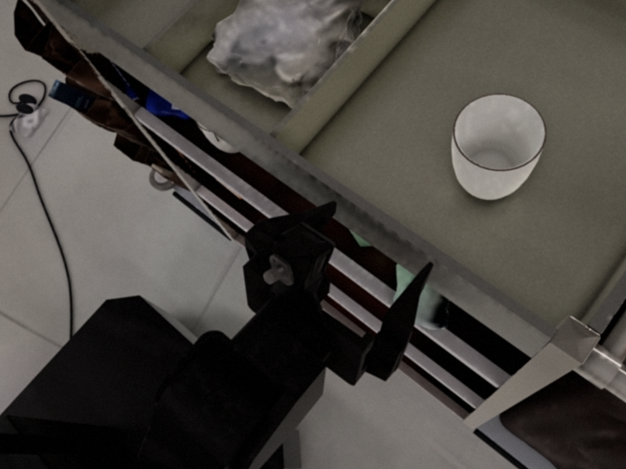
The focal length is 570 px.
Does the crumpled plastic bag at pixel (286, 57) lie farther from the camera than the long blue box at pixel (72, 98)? No
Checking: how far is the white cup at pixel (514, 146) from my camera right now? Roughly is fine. About 0.56 meters
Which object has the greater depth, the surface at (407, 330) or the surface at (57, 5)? The surface at (57, 5)
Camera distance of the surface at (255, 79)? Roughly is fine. About 0.62 meters
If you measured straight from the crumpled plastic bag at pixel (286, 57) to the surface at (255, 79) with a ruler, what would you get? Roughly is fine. About 0.04 meters
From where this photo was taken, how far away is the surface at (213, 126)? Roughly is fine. About 0.63 meters
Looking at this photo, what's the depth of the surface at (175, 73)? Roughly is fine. About 0.60 meters
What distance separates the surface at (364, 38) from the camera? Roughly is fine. About 0.58 meters
